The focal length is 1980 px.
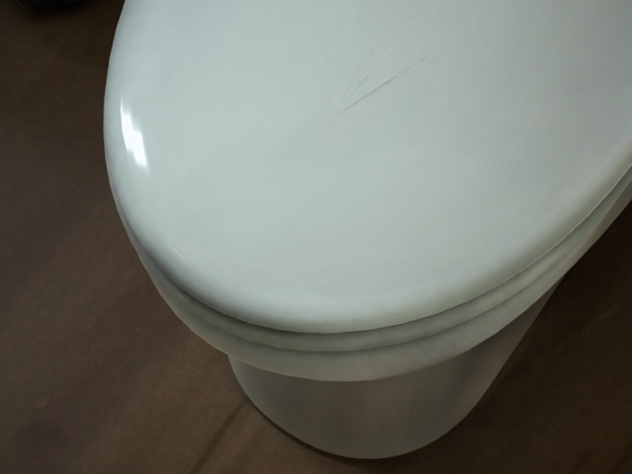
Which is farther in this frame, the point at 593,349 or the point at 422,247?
the point at 593,349

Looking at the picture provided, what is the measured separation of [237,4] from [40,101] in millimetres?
529

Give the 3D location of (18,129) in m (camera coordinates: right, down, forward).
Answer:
(-0.266, -0.096, 1.767)

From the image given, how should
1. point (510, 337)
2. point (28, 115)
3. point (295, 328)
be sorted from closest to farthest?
point (295, 328), point (510, 337), point (28, 115)

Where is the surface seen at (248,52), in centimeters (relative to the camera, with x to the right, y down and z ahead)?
(-4.3, -11.9, 127.2)

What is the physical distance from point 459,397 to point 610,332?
161mm

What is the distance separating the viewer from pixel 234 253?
3.952ft

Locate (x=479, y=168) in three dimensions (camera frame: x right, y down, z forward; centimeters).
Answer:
(10.2, -4.2, 122.6)

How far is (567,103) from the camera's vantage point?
124.3 cm

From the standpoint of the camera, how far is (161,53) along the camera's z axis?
1273 mm

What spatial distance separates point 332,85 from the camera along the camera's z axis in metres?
1.26

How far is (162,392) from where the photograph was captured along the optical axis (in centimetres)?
165.6

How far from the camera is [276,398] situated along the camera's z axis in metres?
1.61

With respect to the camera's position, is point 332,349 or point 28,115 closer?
point 332,349

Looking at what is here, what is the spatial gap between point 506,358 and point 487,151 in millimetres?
450

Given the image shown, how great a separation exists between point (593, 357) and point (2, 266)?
51.2 centimetres

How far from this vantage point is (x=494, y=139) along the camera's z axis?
4.051ft

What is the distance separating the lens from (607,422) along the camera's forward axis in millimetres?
1643

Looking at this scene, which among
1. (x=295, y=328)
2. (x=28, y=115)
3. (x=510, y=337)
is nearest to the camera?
(x=295, y=328)

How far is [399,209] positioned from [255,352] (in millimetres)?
128

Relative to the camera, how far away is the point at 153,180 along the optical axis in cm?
122.9

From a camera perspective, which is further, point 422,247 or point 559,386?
point 559,386

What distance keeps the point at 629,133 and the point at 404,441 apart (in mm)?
457
